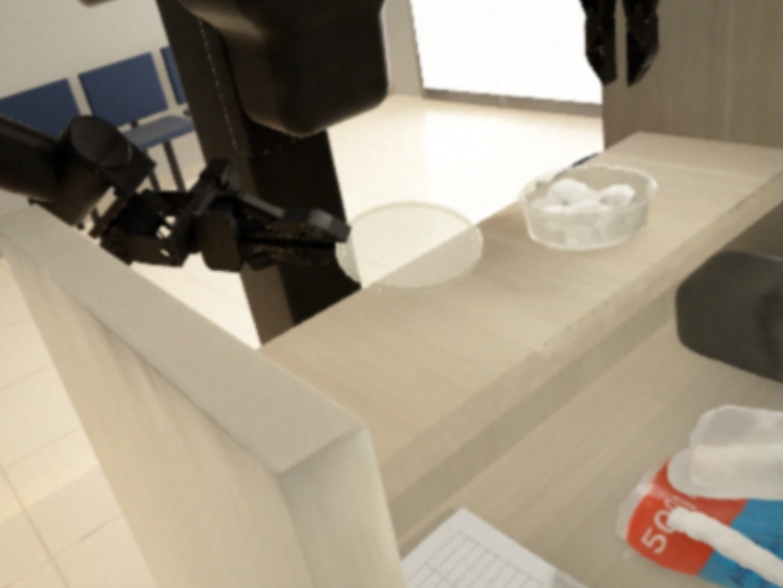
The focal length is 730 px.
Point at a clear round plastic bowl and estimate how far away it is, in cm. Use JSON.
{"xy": [632, 215], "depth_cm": 81.1}
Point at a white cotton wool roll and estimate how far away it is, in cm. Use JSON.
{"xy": [729, 462], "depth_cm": 77.1}
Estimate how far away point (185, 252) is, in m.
0.838
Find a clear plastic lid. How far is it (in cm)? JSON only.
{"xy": [439, 252], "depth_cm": 77.3}
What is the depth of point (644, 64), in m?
0.822
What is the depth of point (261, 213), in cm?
80.9
